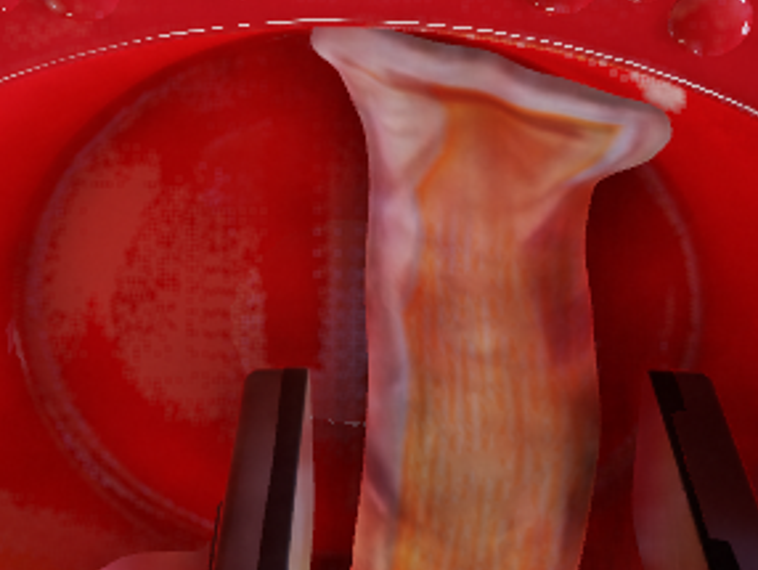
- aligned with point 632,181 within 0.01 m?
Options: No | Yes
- No
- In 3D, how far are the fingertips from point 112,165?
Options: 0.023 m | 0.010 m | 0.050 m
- 0.050 m
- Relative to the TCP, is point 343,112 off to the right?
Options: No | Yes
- No
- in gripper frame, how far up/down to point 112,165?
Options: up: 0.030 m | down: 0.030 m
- up: 0.030 m
